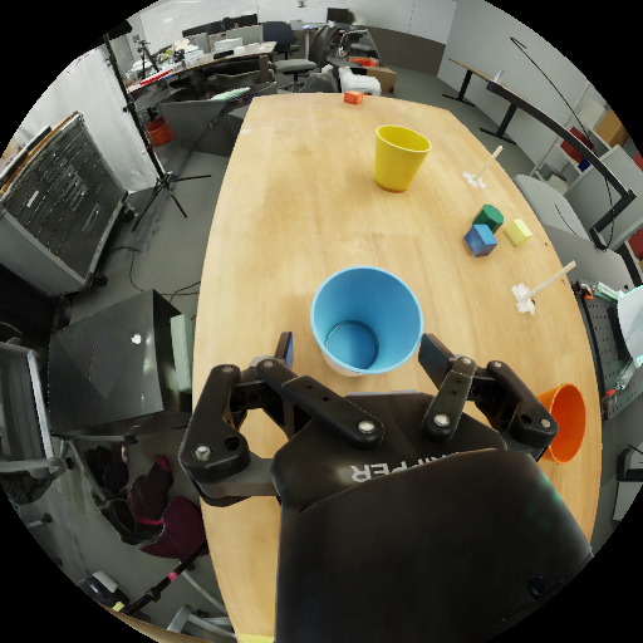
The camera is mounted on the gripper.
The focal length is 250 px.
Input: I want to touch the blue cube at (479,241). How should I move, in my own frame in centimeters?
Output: 18.7 cm right; 7.1 cm up; 13.3 cm forward.
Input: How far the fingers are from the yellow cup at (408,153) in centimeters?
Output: Around 24.7 cm.
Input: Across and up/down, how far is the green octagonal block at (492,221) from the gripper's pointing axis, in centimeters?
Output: 22.0 cm right; 10.3 cm up.
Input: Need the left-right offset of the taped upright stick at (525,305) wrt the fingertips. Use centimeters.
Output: 26.1 cm right.
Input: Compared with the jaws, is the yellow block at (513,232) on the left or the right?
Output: Right.
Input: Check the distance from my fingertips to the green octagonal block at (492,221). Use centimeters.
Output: Around 28.4 cm.
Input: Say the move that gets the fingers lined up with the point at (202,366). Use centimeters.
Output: 14.3 cm left; 5.3 cm down.
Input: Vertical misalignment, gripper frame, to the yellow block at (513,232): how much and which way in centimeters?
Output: 9.5 cm up.
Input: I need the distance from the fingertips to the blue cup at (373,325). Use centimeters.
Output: Around 7.0 cm.
